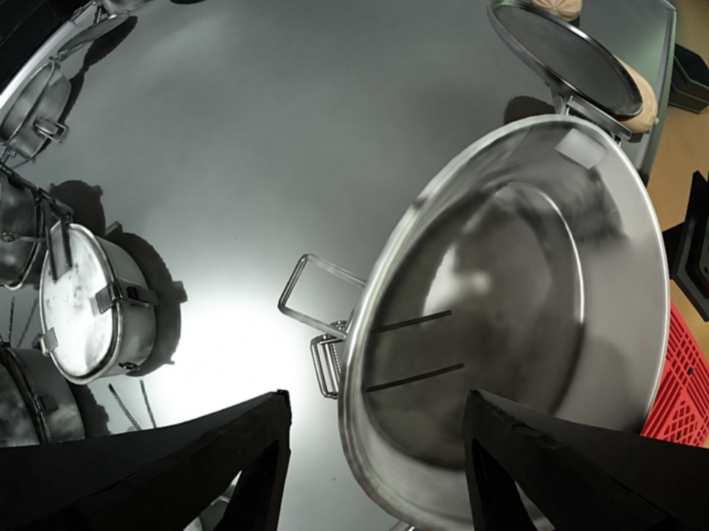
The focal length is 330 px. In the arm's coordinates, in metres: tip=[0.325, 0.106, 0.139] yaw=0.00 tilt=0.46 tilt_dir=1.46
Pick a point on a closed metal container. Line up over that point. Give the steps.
Closed metal container: pixel (91, 298)
Spot straight below the gripper: (370, 381)
Gap right in the image ≈ -0.245 m
Gap up in the image ≈ 0.032 m
Image right, in the arm's axes = (cos(yaw), sin(yaw)) = (cos(0.00), sin(0.00)) = (1.000, 0.000)
Image up, in the arm's axes = (-sin(yaw), cos(yaw)) = (0.000, 1.000)
Move = gap right * image right + gap up * image up = -0.245 * (1.000, 0.000) + 0.032 * (0.000, 1.000) = (-0.245, 0.032) m
Target = tip + move = (0.325, 0.106) + (-0.245, 0.032) = (0.080, 0.138) m
Length of the move = sqrt((-0.245)^2 + 0.032^2) = 0.247 m
Lined up before the move (within 0.02 m)? 0.247 >= 0.02, so no
